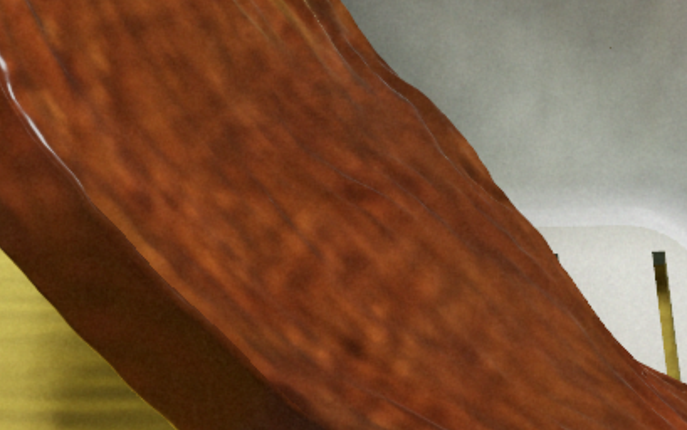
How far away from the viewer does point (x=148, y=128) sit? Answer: 37.0 centimetres
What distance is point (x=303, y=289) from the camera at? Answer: 37.1 centimetres
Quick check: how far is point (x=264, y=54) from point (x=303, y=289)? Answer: 3.1 centimetres
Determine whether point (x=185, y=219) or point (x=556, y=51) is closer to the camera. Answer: point (x=185, y=219)
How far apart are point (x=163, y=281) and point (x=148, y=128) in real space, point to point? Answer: 2.2 centimetres
